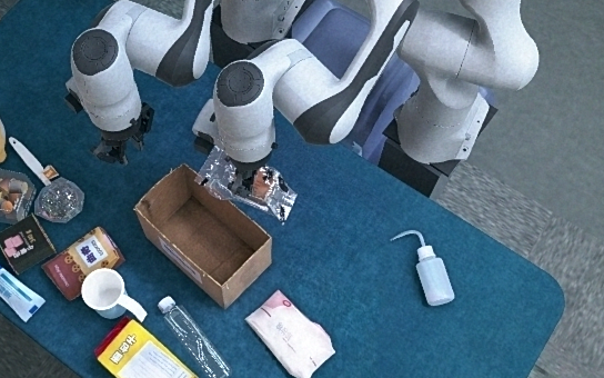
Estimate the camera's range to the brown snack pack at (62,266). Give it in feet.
roughly 5.0 ft
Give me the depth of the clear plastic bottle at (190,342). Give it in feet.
roughly 4.8 ft
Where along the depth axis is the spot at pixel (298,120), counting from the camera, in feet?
roughly 3.7 ft
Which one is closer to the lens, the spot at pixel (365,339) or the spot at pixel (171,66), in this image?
the spot at pixel (171,66)
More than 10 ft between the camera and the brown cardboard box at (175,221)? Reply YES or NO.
NO
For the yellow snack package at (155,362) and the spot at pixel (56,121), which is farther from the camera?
the spot at pixel (56,121)
